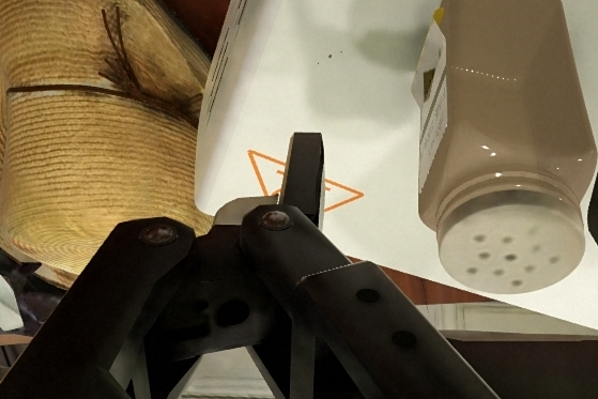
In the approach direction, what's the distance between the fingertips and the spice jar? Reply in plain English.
The remaining forward travel before the fingers are even with the spice jar is 27 millimetres.
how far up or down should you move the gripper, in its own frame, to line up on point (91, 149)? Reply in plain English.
The TCP, moving up or down in the gripper's frame to center on point (91, 149), needs to go 113 millimetres down.
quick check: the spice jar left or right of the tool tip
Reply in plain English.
To bring the tool in line with the spice jar, nudge it right.
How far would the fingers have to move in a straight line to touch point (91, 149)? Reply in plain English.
Point (91, 149) sits 329 millimetres from the gripper's fingertips.
